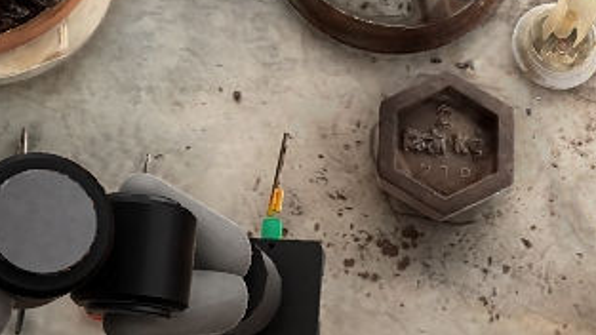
The dark brown hexagonal weight at (x=429, y=122) has a width of 4.0 inches.
The estimated depth of the dark brown hexagonal weight at (x=429, y=122) from the camera is 29.6 inches.
